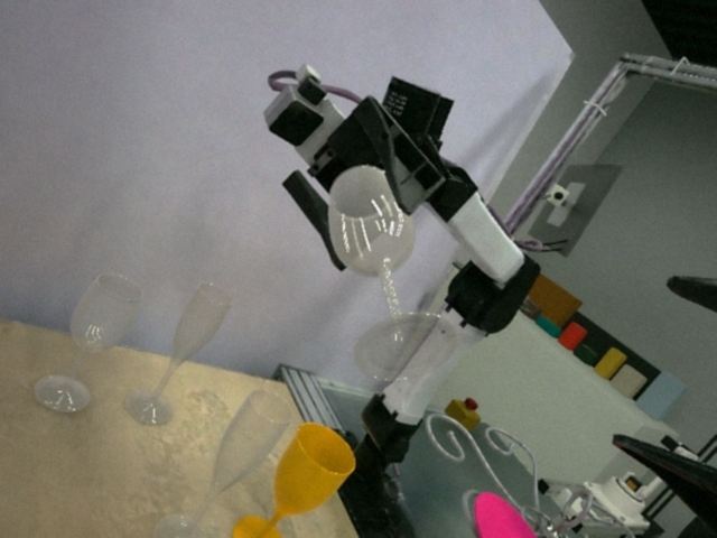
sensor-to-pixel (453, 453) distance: 118.9cm
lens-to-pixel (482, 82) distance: 103.2cm
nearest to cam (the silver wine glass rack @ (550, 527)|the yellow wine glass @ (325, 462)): The silver wine glass rack
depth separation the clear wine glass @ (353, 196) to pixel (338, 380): 78.8cm
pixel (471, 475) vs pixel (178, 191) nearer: Pixel (178, 191)
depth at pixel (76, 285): 80.3cm
